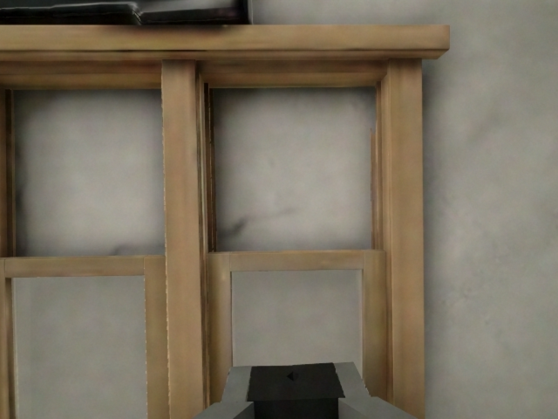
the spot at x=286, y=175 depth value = 11.4 cm
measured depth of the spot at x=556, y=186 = 11.3 cm
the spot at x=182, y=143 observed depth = 9.8 cm
